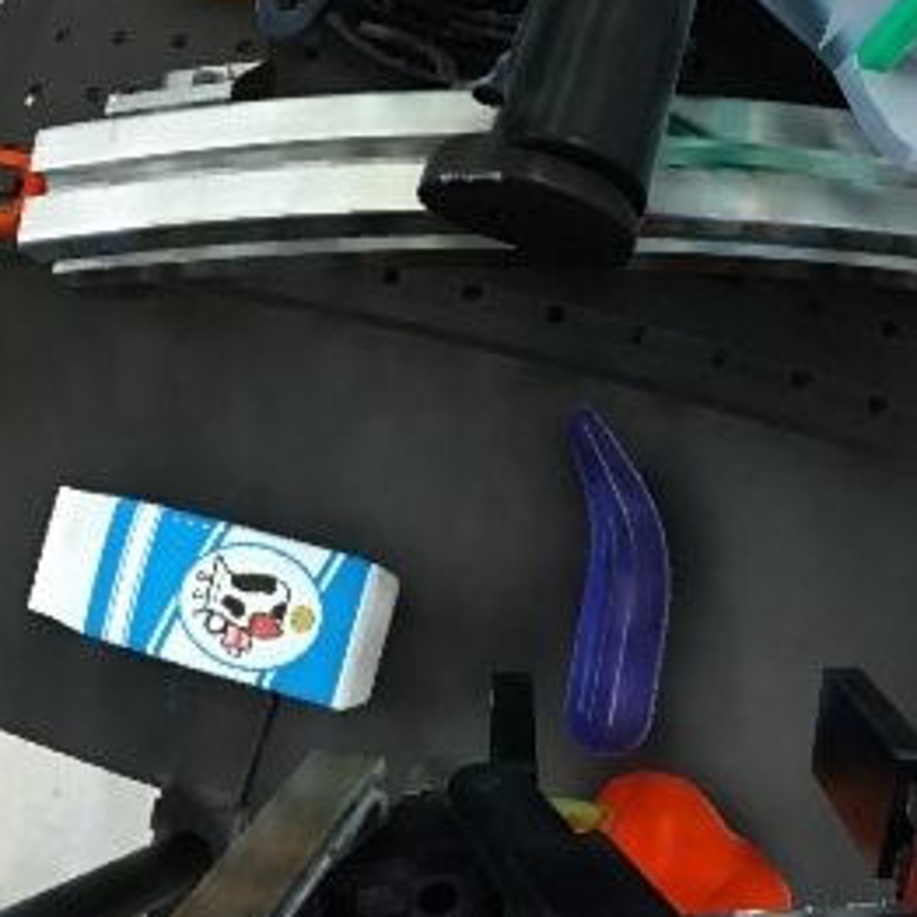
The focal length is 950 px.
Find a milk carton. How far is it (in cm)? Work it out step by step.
Pixel: (131, 582)
Endpoints: (194, 667), (233, 525)
Size in the image = sqrt((233 - 194)^2 + (667 - 525)^2) = 147 px
Actual size: about 3.9 cm
Depth = focal length * actual size / size in the image = 950 * 3.9 / 147 = 25.2 cm
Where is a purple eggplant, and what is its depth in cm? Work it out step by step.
Pixel: (628, 687)
Endpoints: (614, 755), (618, 444)
Size in the image = sqrt((618 - 614)^2 + (755 - 444)^2) = 311 px
Actual size: about 8.5 cm
Depth = focal length * actual size / size in the image = 950 * 8.5 / 311 = 26.0 cm
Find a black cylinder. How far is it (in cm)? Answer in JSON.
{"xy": [554, 92], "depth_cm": 19.0}
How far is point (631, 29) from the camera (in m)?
0.192
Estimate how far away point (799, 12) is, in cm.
20.2
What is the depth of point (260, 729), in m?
0.274
